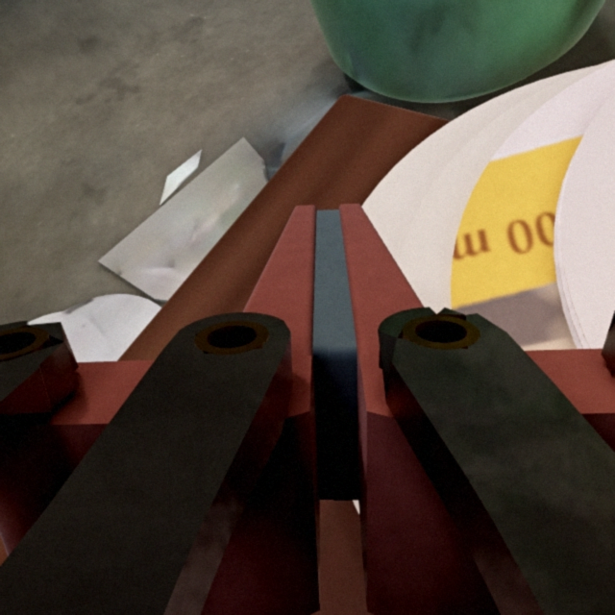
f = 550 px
Operator: State the gripper-frame displacement from the fingertips to pixel [580, 282]. I need it in mm. Format: JSON Positive means left and up and forward.
Robot: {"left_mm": -63, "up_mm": -14, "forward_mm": 25}
Operator: Given the gripper's current pointing direction, how far ahead of the fingertips is pixel [368, 198], in mm? Format: JSON
Robot: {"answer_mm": 80}
Operator: find the forward offset of pixel [406, 193] from the fingertips along the gripper's pointing direction
I need it in mm. Format: JSON
Robot: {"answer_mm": 78}
